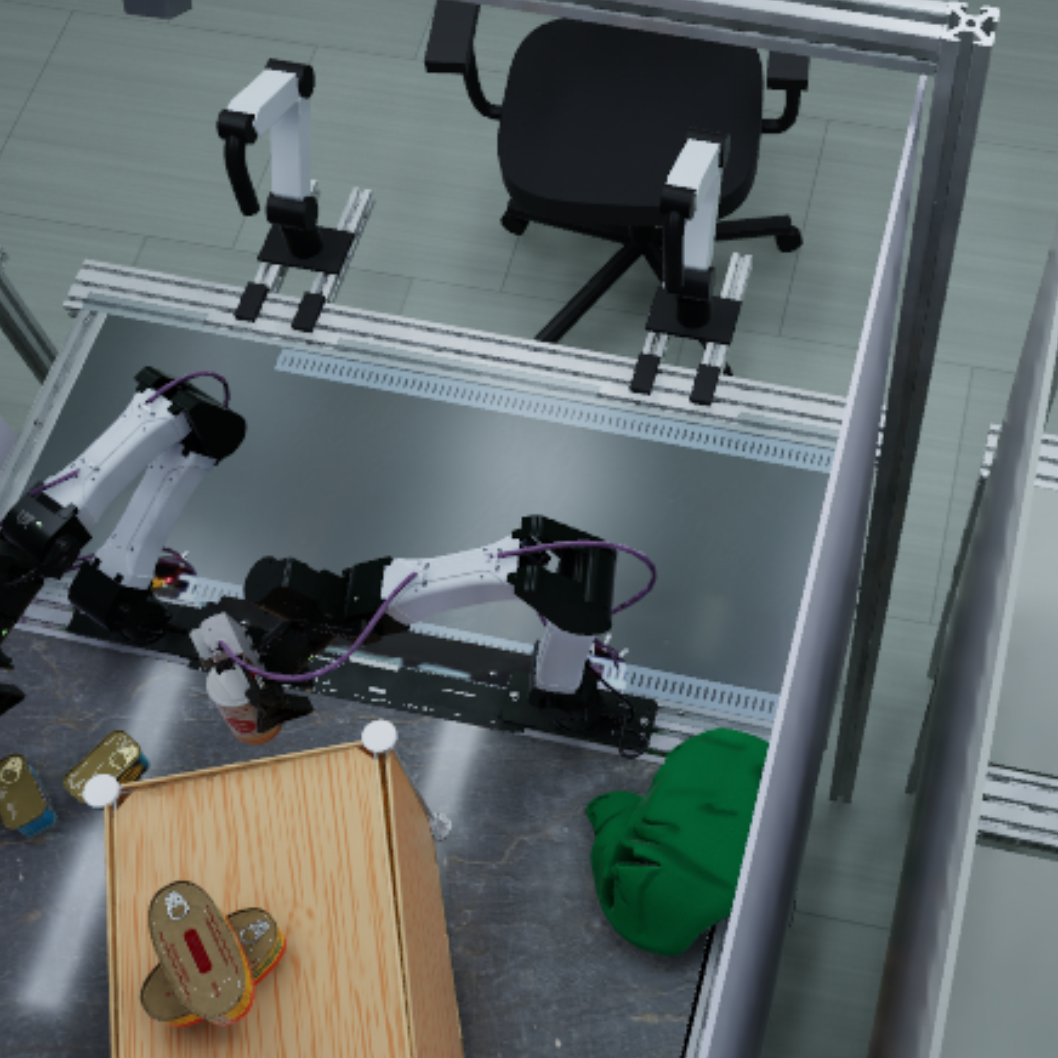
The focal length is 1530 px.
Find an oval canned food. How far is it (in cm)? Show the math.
Position in the image: (173, 911)
Endpoints: (165, 885), (234, 1023)
Size in pixels = √((234 - 165)² + (1023 - 885)²) = 154 px
Actual size ≈ 15.7 cm
Distance = focal length × actual size / size in pixels = 1530 × 15.7 / 154 = 156.0 cm
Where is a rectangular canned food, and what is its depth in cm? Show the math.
Position in the image: (27, 814)
Endpoints: (2, 759), (36, 834)
Size in pixels = √((36 - 2)² + (834 - 759)²) = 82 px
Actual size ≈ 10.6 cm
Distance = focal length × actual size / size in pixels = 1530 × 10.6 / 82 = 197.8 cm
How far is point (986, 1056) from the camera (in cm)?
183.8
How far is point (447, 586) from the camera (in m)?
1.659
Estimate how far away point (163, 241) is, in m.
3.322
